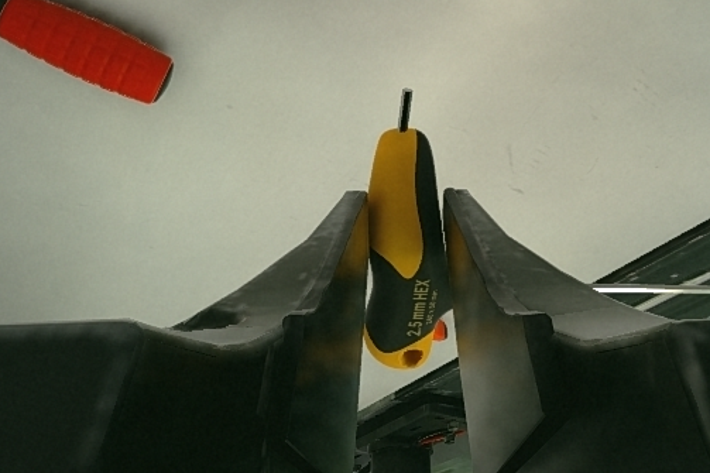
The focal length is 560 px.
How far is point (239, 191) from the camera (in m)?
0.301
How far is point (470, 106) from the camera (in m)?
0.265
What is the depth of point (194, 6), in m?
0.216
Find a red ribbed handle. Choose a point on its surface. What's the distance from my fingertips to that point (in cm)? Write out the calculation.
Where the fingertips would meet: at (407, 187), depth ≈ 14.4 cm
Red ribbed handle: at (150, 74), depth ≈ 21.3 cm
Ahead = object depth − fingertip depth = 21.3 − 14.4 = 6.9 cm
Right of the fingertips ≈ -9.9 cm
Down from the fingertips ≈ -3.9 cm
Straight-line distance = √(ahead² + right² + down²) = √(6.9² + (-9.9)² + (-3.9)²) = 12.7 cm
